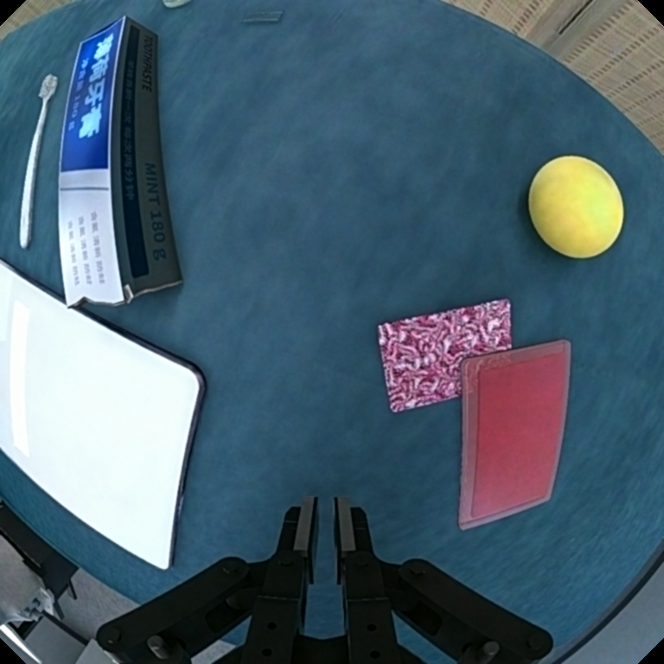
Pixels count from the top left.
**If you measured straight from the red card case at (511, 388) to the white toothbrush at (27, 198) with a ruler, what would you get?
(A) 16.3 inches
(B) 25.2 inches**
A

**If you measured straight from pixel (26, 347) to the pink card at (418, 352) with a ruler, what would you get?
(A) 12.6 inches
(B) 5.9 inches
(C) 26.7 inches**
A

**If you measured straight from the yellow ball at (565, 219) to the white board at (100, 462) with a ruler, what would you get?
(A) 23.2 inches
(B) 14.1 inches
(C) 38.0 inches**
B

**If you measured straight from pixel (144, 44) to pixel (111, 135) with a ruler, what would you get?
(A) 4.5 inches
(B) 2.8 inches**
A

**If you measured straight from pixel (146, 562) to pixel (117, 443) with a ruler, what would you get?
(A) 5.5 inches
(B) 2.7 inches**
A

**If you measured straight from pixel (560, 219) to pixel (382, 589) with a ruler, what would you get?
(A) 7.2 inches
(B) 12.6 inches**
A

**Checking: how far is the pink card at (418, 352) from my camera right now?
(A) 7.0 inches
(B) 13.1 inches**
A

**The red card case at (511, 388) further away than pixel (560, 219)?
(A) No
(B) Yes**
B

